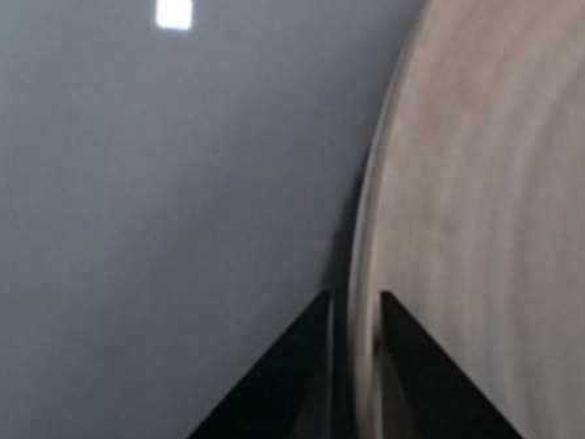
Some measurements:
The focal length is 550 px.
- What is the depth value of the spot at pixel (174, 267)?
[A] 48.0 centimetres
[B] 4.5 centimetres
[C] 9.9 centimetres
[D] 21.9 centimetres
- [C]
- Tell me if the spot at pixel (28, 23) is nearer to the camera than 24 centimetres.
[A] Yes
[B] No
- [A]
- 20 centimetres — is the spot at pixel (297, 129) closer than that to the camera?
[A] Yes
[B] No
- [A]
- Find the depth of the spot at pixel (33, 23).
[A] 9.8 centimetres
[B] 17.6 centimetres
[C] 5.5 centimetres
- [A]
